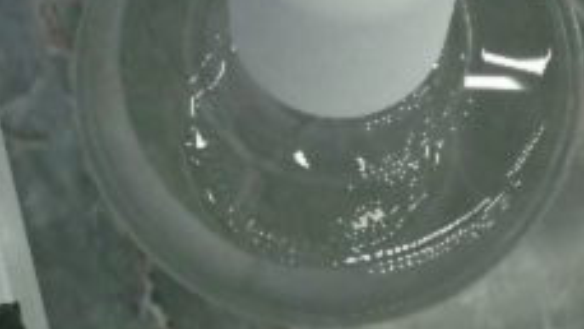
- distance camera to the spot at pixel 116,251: 25.0 centimetres
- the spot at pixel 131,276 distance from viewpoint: 24.9 centimetres
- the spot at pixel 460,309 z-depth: 24.9 centimetres
